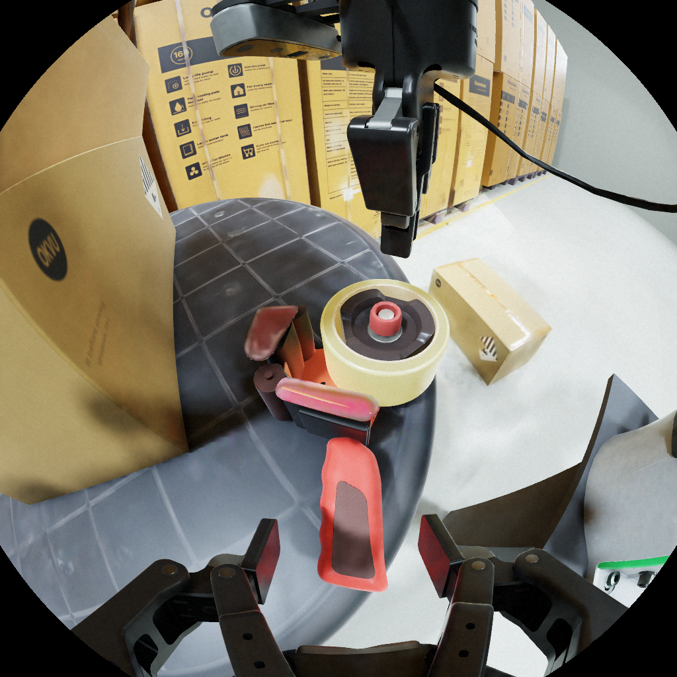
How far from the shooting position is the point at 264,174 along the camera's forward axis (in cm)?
76.5

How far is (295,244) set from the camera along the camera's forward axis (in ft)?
1.286

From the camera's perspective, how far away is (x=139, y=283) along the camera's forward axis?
220 mm

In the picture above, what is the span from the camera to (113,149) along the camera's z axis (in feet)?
0.589

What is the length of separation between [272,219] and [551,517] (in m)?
0.624

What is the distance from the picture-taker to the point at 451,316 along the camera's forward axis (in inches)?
42.74

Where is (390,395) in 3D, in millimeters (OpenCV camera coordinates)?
(37, 40, 191)

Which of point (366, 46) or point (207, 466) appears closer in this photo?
point (366, 46)

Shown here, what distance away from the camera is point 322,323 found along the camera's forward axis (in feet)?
0.660

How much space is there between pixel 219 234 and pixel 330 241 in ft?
0.717

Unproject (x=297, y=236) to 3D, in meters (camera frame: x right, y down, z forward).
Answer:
(-0.065, -0.162, 0.409)

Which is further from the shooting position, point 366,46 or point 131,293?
point 131,293

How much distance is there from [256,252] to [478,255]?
161.0 cm

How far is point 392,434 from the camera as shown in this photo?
0.205m

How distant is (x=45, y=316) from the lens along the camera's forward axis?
0.076 meters

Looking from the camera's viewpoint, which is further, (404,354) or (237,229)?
(237,229)

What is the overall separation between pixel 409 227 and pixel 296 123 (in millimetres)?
859
